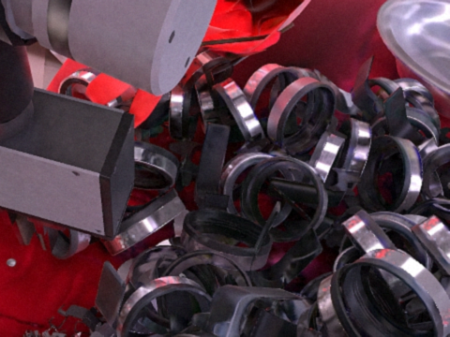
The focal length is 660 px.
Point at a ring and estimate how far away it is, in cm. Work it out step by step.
Position in the image: (352, 279)
Edge pixels: (342, 292), (446, 292)
Size in pixels = 446 - 342 = 104 px
Physical size ~ 7.2 cm
Depth = focal length * physical size / size in pixels = 660 * 7.2 / 104 = 45.7 cm
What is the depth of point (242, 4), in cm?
78.4
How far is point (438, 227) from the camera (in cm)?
45.3
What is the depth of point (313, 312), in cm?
45.1
